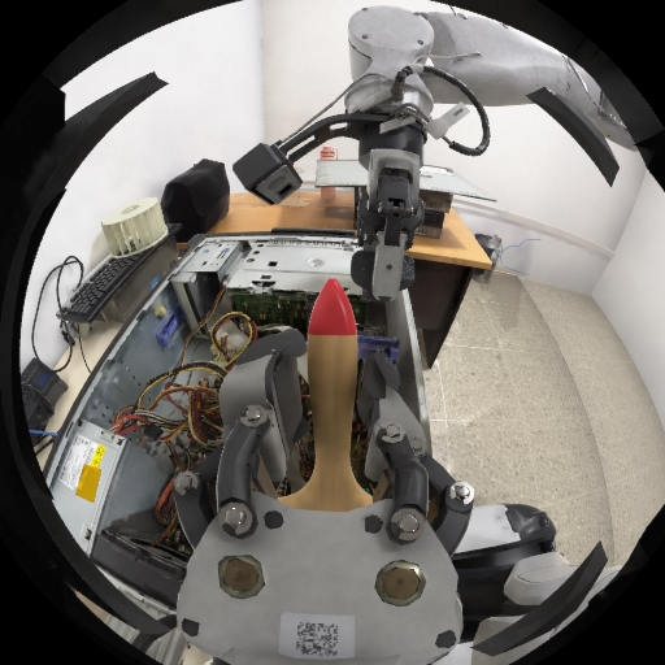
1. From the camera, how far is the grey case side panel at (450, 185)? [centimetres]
77.2 centimetres.
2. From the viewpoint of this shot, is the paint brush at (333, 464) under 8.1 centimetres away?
No.
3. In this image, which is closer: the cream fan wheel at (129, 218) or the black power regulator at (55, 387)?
The black power regulator.
